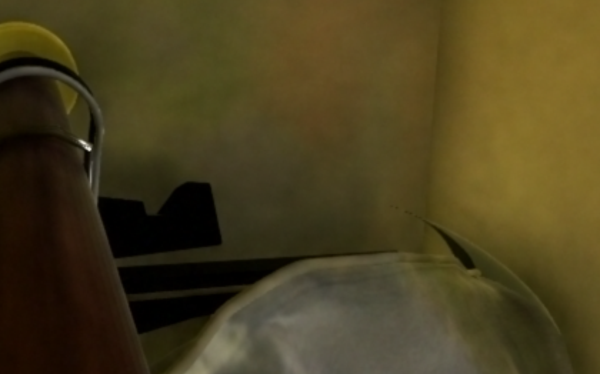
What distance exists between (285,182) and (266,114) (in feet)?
0.176

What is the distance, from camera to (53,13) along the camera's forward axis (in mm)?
170

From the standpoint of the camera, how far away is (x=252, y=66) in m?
0.244

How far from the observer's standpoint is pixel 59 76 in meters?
0.133

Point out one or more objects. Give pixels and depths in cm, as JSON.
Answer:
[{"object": "black notched slab", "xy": [189, 229], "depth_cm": 21.3}]

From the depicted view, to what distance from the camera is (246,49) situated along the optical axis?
0.778ft

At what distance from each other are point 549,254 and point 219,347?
0.241 m

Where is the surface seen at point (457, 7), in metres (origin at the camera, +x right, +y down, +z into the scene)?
(0.082, -0.109, 0.292)

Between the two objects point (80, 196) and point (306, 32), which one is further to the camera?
point (306, 32)

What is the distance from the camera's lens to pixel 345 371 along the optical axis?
17.7cm

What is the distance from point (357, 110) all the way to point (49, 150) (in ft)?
0.767

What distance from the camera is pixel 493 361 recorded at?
10.26 inches

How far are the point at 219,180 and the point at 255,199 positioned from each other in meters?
0.033

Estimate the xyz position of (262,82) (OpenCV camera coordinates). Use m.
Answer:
(-0.027, -0.063, 0.253)

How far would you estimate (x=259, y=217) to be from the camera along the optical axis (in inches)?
12.02

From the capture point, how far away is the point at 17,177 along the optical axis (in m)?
0.079
